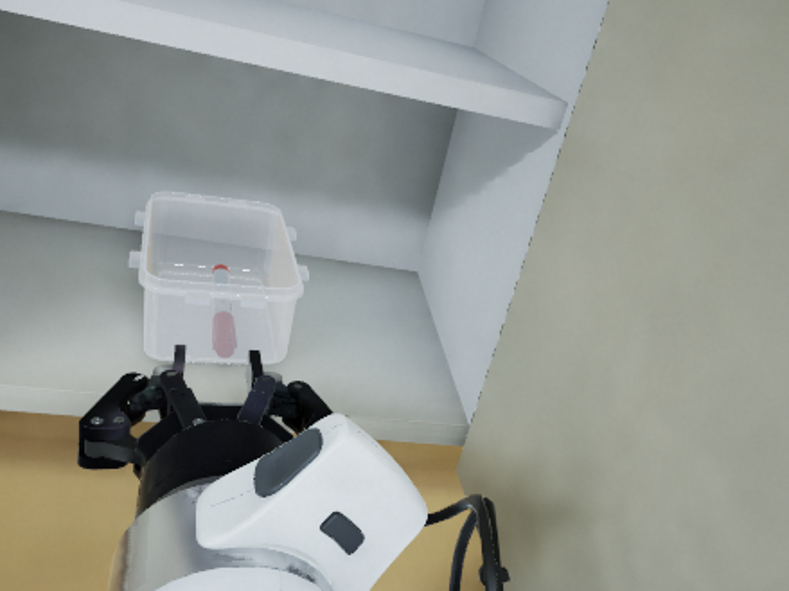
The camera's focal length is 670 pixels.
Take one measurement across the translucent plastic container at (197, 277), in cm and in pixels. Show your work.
Physical size ≈ 12.1 cm
Edge pixels: (138, 275), (301, 282)
Size in the image = √((301 - 138)² + (282 - 275)²) = 163 px
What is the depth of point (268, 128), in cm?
68.1
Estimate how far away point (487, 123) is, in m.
0.602
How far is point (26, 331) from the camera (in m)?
0.522
